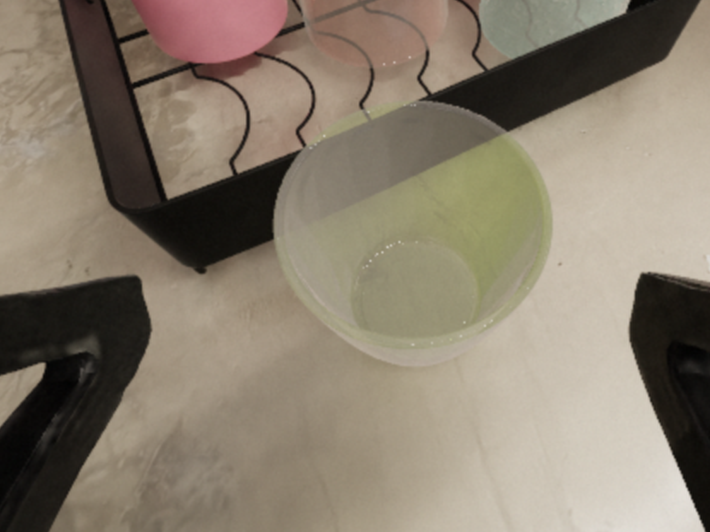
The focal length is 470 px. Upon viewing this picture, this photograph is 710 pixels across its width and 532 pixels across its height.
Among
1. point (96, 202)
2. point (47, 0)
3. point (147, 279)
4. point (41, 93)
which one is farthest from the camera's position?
point (47, 0)

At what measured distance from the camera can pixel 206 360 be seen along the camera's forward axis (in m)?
0.226

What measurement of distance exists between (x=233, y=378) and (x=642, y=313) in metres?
0.180

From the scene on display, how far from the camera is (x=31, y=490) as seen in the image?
7.3 centimetres

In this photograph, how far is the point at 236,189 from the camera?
0.564 feet

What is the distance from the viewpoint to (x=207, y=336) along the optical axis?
0.230 m

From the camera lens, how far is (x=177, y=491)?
0.208m

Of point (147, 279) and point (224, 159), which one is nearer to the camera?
point (147, 279)

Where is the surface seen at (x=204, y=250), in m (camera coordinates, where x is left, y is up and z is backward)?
(0.059, 0.008, -0.199)

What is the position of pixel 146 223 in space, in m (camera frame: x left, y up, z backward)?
(0.071, 0.016, -0.173)

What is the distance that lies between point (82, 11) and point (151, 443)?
206 mm

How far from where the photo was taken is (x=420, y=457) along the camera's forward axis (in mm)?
198

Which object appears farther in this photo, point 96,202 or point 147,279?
point 96,202

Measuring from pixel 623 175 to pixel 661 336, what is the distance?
0.642ft

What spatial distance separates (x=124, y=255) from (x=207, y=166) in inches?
2.40

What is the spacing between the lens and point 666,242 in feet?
0.704

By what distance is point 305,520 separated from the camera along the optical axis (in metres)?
0.197
